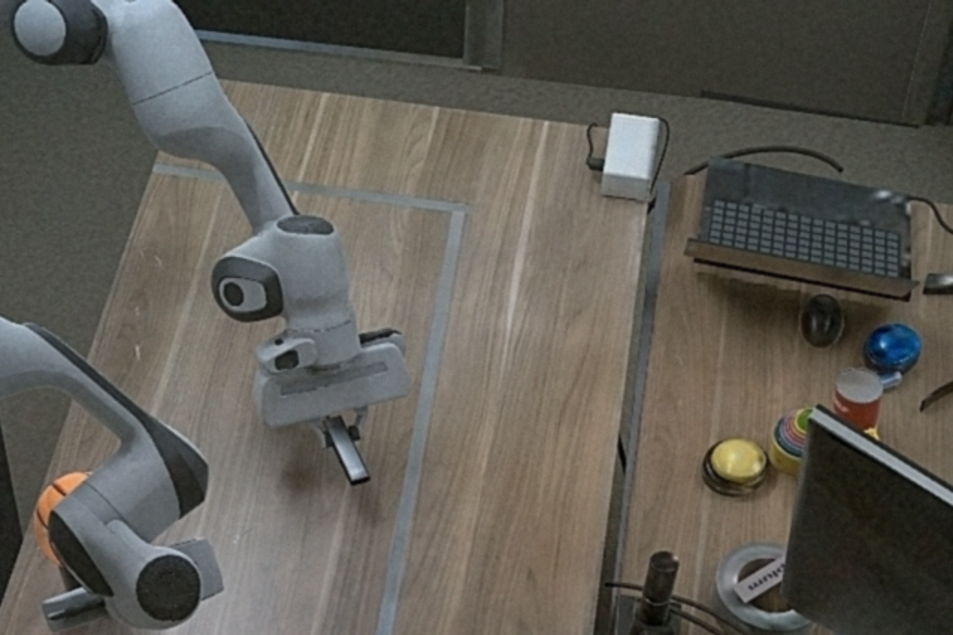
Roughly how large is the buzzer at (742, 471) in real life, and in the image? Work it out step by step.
Actual size ≈ 8.9 cm
Edges: (706, 453), (764, 482)
Size in pixels = √((764 - 706)² + (482 - 453)²) = 65 px
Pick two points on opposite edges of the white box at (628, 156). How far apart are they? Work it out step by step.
Actual size ≈ 7.1 cm
Edges: (606, 154), (654, 160)
Size in pixels = √((654 - 606)² + (160 - 154)²) = 48 px
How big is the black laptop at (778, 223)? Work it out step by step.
Actual size ≈ 31.6 cm
Edges: (702, 209), (911, 249)
Size in pixels = √((911 - 702)² + (249 - 209)²) = 213 px
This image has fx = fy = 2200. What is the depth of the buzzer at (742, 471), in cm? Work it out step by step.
Distance = focal length × actual size / size in pixels = 2200 × 8.9 / 65 = 301.2 cm
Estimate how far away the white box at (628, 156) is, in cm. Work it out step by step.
Distance = focal length × actual size / size in pixels = 2200 × 7.1 / 48 = 325.4 cm
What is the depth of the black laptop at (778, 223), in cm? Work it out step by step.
Distance = focal length × actual size / size in pixels = 2200 × 31.6 / 213 = 326.4 cm
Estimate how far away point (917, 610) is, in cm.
245.2
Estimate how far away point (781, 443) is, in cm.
297.1
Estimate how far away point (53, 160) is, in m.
4.546
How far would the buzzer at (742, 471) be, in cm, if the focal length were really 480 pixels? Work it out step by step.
Distance = focal length × actual size / size in pixels = 480 × 8.9 / 65 = 65.7 cm
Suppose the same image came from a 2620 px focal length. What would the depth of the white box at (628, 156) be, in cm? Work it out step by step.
Distance = focal length × actual size / size in pixels = 2620 × 7.1 / 48 = 387.5 cm
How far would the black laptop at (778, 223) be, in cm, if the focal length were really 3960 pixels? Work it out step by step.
Distance = focal length × actual size / size in pixels = 3960 × 31.6 / 213 = 587.5 cm
